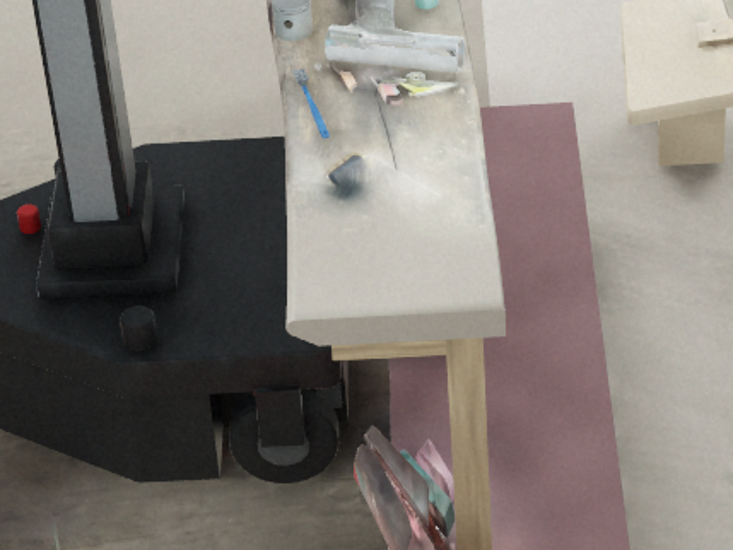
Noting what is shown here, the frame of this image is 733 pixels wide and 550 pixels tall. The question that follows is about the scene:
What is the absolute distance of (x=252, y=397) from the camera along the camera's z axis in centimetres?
375.5

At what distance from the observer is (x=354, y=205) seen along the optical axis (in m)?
3.298

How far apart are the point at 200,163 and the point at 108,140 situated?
0.402 m

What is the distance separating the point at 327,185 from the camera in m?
3.340

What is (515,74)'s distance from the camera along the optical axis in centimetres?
472.9

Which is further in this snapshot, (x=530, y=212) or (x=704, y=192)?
(x=704, y=192)

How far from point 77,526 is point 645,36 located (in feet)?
4.641

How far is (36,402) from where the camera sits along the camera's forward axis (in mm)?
3835

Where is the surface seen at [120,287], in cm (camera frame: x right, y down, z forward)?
(-38.5, 2.0, 377.4)

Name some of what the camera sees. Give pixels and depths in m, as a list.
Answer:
- grey metal machine housing [375, 2]: 3.612 m
- grey motorcycle piston [294, 5]: 3.601 m

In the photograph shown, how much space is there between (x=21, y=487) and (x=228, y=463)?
33.5 centimetres

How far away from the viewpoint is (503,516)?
11.405 ft

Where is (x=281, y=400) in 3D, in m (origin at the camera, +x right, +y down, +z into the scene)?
(-0.131, 0.192, 3.689)

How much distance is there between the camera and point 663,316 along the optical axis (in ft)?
13.513

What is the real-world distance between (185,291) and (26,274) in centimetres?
26.6

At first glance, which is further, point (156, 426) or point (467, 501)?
point (156, 426)

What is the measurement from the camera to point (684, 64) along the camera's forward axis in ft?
14.237

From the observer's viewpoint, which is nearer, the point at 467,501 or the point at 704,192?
the point at 467,501
